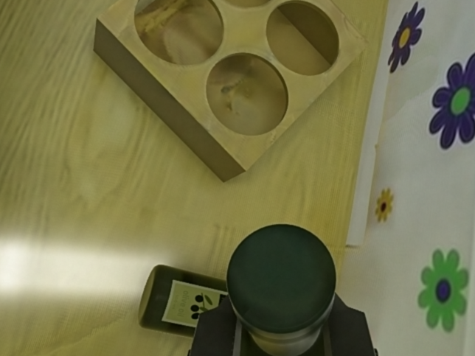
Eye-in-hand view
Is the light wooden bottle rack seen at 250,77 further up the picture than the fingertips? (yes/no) Yes.
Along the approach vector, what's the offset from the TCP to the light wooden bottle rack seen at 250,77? Roughly 11.1 in.
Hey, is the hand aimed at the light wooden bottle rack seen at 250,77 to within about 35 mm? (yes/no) No
